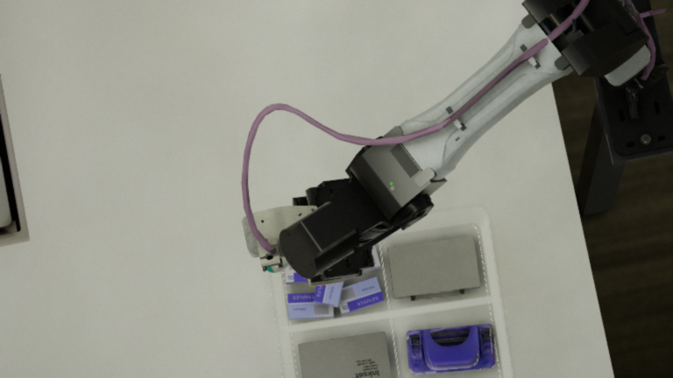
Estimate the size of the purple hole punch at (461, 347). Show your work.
True size ≈ 9.7 cm
Edge pixels: (407, 353), (494, 345)
Size in pixels = √((494 - 407)² + (353 - 345)²) = 87 px
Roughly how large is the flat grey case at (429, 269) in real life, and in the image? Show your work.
True size ≈ 9.7 cm
Edge pixels: (390, 275), (477, 263)
Size in pixels = √((477 - 390)² + (275 - 263)²) = 88 px
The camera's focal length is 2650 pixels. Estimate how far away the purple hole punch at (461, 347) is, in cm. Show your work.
Distance = focal length · true size / size in pixels = 2650 · 9.7 / 87 = 295.5 cm
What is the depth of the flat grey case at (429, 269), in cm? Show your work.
Distance = focal length · true size / size in pixels = 2650 · 9.7 / 88 = 292.1 cm
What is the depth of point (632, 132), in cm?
296.1
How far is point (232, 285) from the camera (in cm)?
297.8
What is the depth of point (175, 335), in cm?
297.1
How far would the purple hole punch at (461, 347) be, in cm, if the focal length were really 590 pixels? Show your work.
Distance = focal length · true size / size in pixels = 590 · 9.7 / 87 = 65.8 cm
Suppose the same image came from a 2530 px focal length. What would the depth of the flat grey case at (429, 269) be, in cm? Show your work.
Distance = focal length · true size / size in pixels = 2530 · 9.7 / 88 = 278.9 cm
